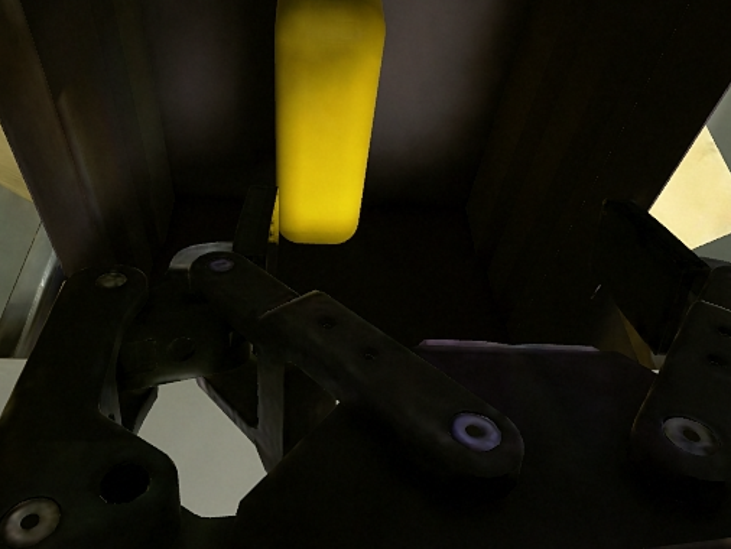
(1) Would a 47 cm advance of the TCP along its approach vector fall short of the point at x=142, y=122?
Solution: No.
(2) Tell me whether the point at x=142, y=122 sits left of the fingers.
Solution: Yes.
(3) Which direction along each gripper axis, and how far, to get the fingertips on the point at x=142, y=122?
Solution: Left by 17.4 cm; down by 7.4 cm; forward by 32.0 cm.
